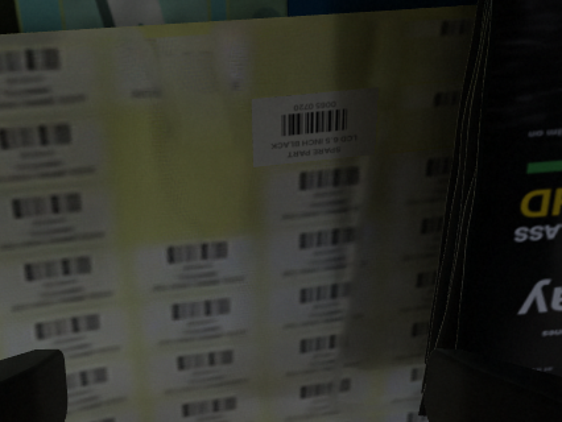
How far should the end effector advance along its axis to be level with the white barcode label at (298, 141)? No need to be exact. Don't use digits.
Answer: eleven centimetres
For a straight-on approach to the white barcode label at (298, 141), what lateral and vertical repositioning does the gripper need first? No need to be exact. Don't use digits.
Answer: two centimetres to the right / one centimetre up
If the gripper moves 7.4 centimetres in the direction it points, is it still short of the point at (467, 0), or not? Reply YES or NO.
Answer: YES
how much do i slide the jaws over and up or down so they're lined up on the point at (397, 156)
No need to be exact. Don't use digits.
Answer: five centimetres to the right / one centimetre up
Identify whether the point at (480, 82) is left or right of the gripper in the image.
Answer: right
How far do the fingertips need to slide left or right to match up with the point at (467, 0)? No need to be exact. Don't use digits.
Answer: seven centimetres to the right
